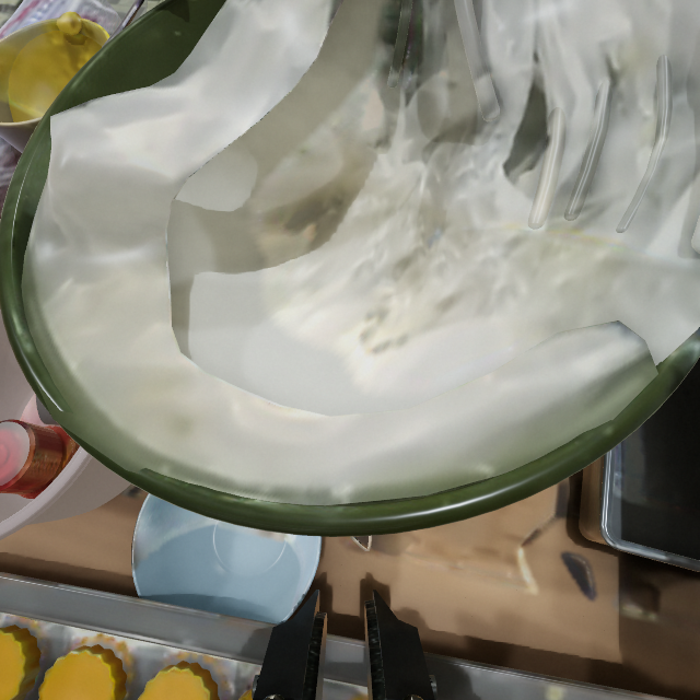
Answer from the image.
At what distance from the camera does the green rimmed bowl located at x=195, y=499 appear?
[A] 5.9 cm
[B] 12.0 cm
[B] 12.0 cm

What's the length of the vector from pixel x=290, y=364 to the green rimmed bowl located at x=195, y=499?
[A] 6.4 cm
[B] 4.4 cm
[A] 6.4 cm

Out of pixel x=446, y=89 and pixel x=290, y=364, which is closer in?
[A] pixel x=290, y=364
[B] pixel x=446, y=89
[A] pixel x=290, y=364

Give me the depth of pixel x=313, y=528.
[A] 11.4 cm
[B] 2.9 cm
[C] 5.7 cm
[A] 11.4 cm

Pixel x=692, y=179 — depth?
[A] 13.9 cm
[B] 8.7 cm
[A] 13.9 cm

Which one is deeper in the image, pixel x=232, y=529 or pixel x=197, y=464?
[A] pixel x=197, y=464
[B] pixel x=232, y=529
[B] pixel x=232, y=529

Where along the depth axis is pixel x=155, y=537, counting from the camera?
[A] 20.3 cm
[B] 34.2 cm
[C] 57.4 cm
[A] 20.3 cm

